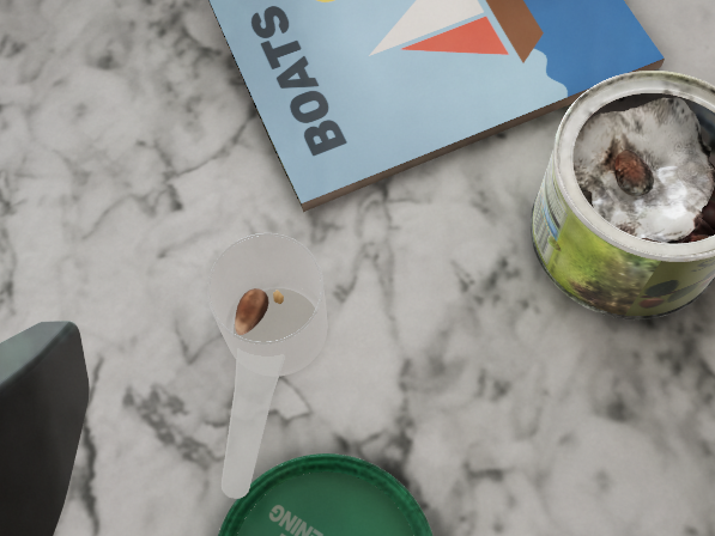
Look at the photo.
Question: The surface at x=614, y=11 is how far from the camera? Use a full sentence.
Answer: Judging by eye, the surface at x=614, y=11 is 0.464 m from the camera.

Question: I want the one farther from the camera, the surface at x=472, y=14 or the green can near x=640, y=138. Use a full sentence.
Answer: Given the surface at x=472, y=14 and the green can near x=640, y=138, the farther one from the lens is the surface at x=472, y=14.

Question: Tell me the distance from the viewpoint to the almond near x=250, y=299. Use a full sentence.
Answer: In camera coordinates, the almond near x=250, y=299 has a depth of 0.403 m.

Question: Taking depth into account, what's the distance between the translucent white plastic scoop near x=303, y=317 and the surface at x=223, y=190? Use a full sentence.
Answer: The surface at x=223, y=190 lies at a distance from the translucent white plastic scoop near x=303, y=317 of about 0.076 m.

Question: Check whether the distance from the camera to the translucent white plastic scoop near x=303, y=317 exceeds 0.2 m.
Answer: Yes.

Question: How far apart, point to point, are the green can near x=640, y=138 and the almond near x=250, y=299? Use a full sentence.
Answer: The distance of the green can near x=640, y=138 from the almond near x=250, y=299 is about 0.179 m.

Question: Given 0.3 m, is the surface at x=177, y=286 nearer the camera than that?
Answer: No.

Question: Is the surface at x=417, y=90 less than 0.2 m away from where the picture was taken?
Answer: No.

